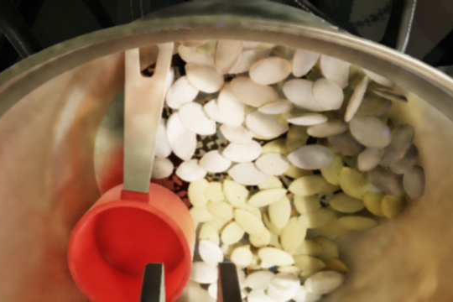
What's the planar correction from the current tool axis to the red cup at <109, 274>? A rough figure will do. Left: 4 centimetres and down: 3 centimetres
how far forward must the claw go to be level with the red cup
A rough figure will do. 4 centimetres
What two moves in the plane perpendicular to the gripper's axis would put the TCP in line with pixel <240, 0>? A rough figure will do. Right: 2 centimetres and up: 9 centimetres
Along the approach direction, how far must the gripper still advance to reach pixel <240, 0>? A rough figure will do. 3 centimetres
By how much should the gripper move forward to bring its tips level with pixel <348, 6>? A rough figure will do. 10 centimetres
